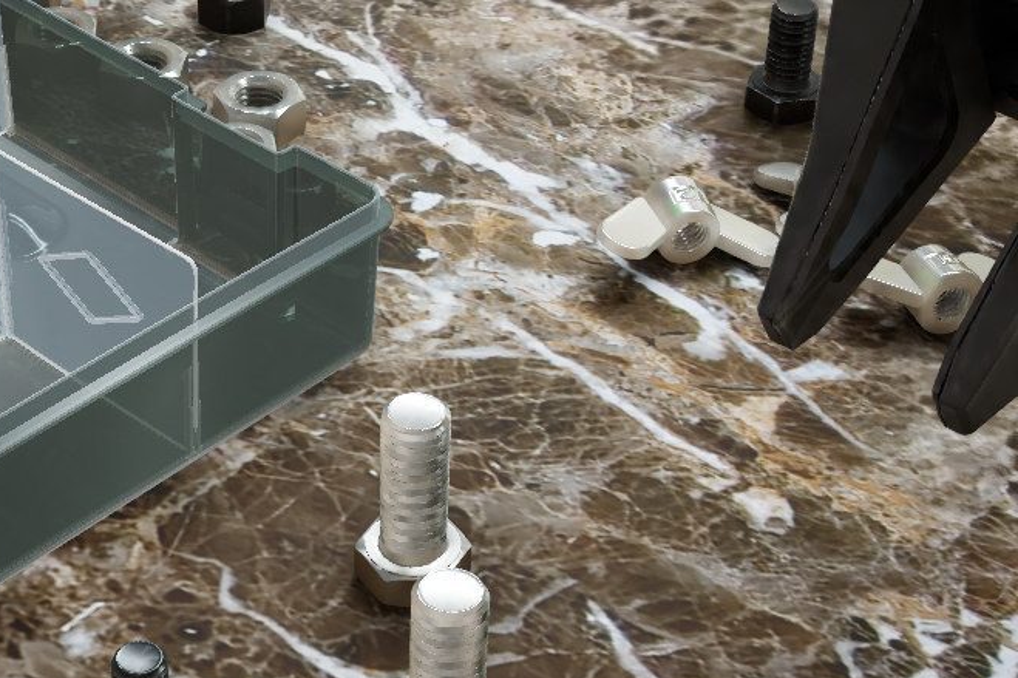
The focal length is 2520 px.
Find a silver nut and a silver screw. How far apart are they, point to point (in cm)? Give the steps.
Silver nut: pixel (280, 115), depth ≈ 71.4 cm
Silver screw: pixel (422, 549), depth ≈ 57.1 cm
Difference across the image ≈ 12.4 cm
Depth difference = 71.4 - 57.1 = 14.3 cm
Straight-line distance = √(difference across the image² + depth difference²) = √(12.4² + 14.3²) = 18.9 cm
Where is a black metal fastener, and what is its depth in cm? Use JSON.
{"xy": [780, 102], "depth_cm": 73.0}
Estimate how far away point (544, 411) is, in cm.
63.3
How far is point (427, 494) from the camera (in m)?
0.561
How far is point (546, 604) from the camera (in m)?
0.579
